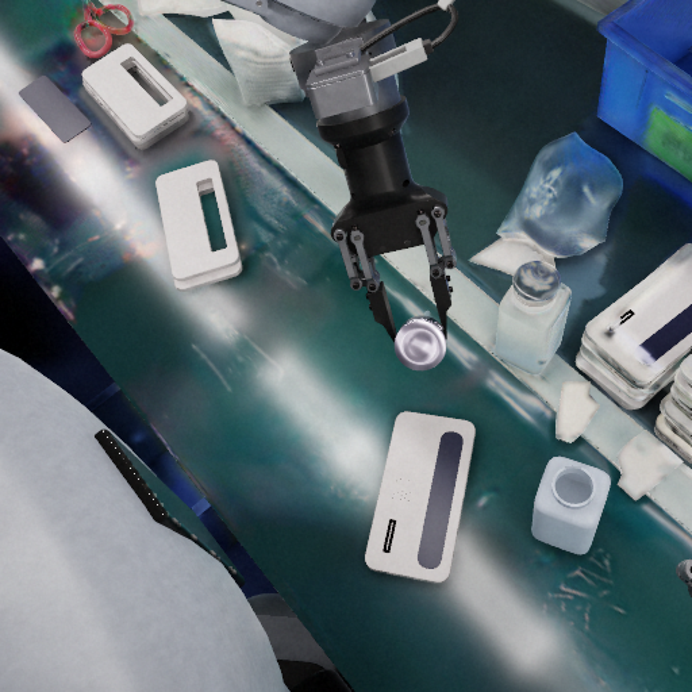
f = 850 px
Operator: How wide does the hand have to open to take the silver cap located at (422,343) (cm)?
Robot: 4.2
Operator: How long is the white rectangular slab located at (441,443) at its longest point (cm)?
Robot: 16.0
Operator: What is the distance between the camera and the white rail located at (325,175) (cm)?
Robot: 101.2
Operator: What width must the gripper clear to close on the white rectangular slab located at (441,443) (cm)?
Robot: 7.9
